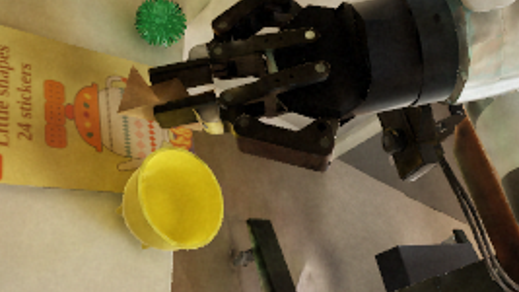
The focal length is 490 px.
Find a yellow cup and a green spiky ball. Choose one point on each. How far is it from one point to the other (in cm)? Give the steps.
Yellow cup: pixel (173, 185), depth ≈ 32.0 cm
Green spiky ball: pixel (158, 26), depth ≈ 36.3 cm
Gap across the image ≈ 11.6 cm
Depth gap = 36.3 − 32.0 = 4.3 cm
Total distance = √(gap across the image² + depth gap²) = √(11.6² + 4.3²) = 12.4 cm
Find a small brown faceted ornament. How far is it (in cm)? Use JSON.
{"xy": [164, 92], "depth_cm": 29.1}
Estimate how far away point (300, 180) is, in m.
1.558
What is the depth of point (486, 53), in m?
0.281
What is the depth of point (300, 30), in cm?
30.1
